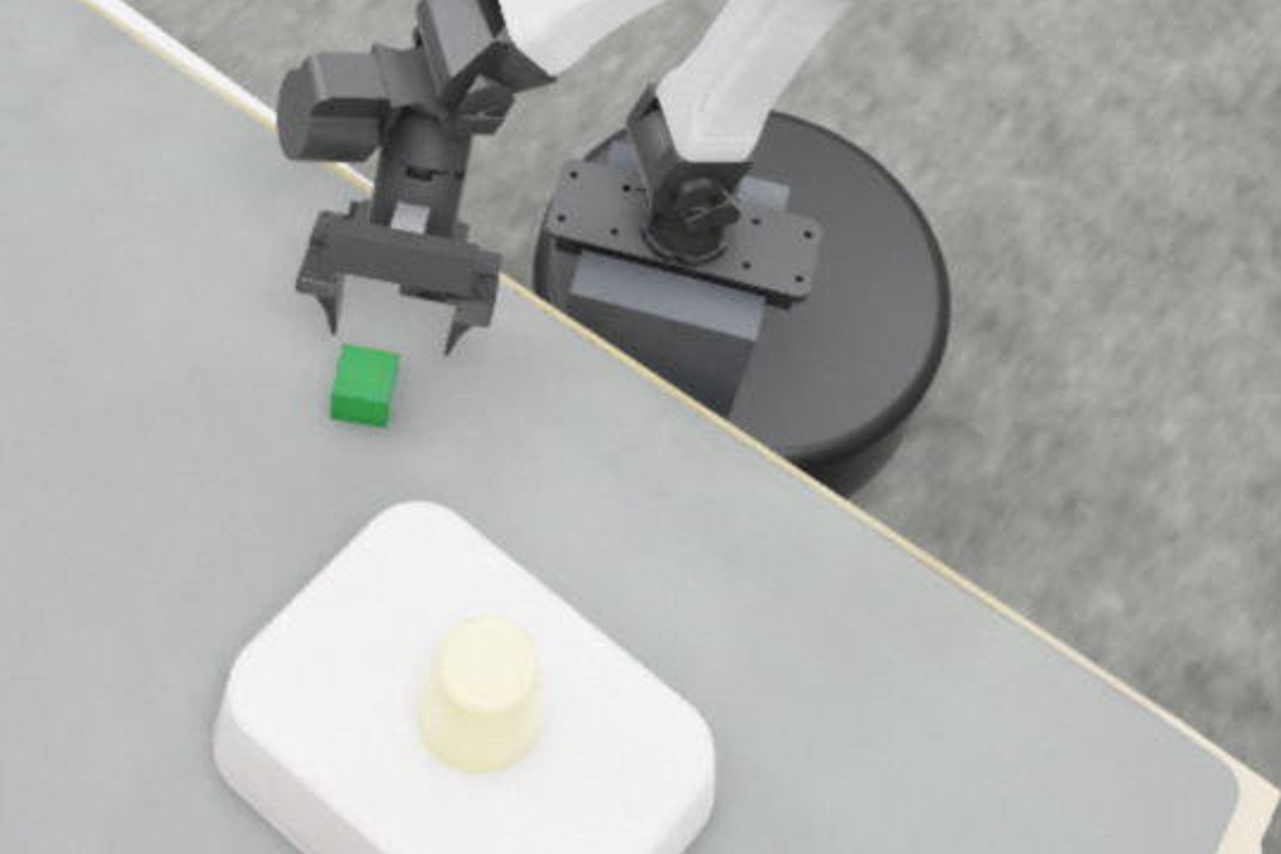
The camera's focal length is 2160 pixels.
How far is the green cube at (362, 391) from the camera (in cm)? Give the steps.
Actual size ≈ 5.2 cm
Edge pixels: (357, 422), (371, 348)
Size in pixels = √((371 − 357)² + (422 − 348)²) = 75 px
Depth = focal length × actual size / size in pixels = 2160 × 5.2 / 75 = 149.8 cm
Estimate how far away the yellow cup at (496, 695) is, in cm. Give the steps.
Actual size ≈ 7.6 cm
Edge pixels: (418, 695), (543, 695)
Size in pixels = 543 − 418 = 125 px
Depth = focal length × actual size / size in pixels = 2160 × 7.6 / 125 = 131.3 cm
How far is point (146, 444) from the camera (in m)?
1.446
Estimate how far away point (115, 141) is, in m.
1.571
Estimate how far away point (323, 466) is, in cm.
146.0
